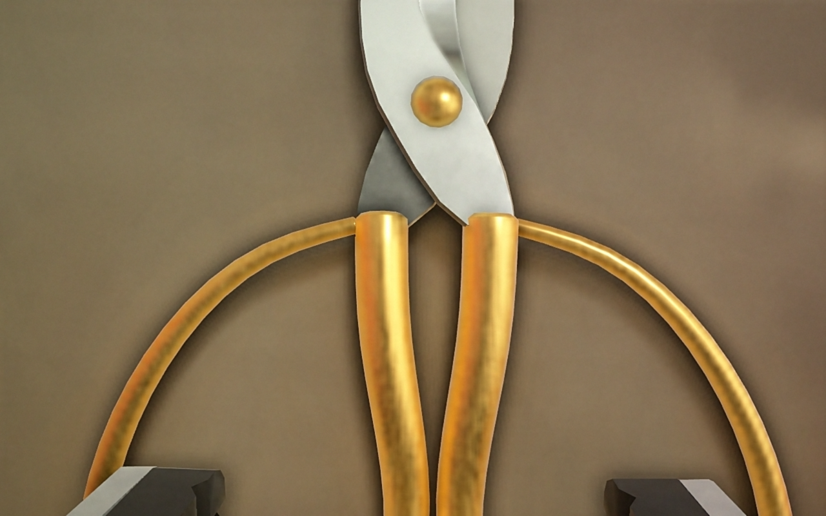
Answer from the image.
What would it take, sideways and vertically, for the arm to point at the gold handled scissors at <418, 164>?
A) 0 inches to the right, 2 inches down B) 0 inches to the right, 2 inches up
B) 0 inches to the right, 2 inches up

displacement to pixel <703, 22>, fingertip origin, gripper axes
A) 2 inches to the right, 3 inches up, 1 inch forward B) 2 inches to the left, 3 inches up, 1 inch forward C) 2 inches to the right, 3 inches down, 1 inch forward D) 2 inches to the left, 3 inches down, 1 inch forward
A) 2 inches to the right, 3 inches up, 1 inch forward

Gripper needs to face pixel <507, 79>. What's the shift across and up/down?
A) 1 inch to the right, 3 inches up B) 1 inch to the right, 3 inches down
A) 1 inch to the right, 3 inches up

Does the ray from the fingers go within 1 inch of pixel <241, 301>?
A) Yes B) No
B) No

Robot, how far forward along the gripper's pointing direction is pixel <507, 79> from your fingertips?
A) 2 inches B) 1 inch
B) 1 inch

